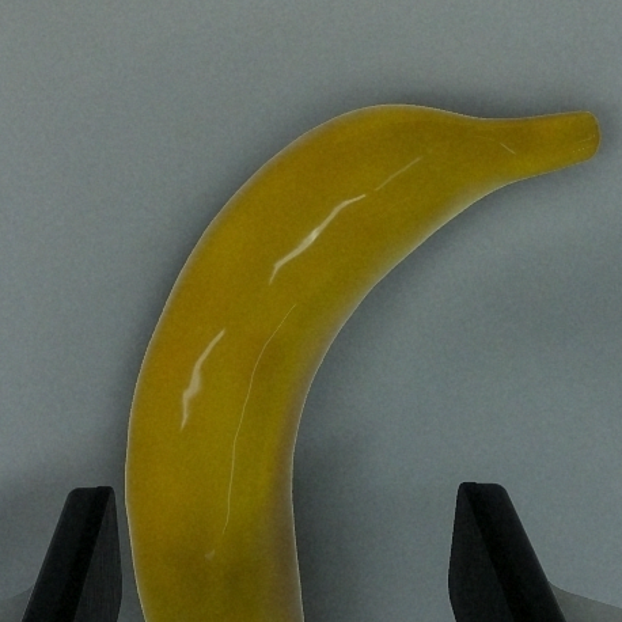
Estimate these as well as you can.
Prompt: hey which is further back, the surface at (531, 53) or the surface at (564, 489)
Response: surface at (564, 489)

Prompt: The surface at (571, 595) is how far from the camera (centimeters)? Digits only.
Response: 11.3

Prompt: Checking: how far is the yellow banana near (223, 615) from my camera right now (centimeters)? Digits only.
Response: 19.1

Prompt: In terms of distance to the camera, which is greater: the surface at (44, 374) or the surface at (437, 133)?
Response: surface at (44, 374)

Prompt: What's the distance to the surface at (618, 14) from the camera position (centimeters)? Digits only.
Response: 19.2

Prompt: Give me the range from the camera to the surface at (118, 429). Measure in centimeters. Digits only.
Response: 21.5

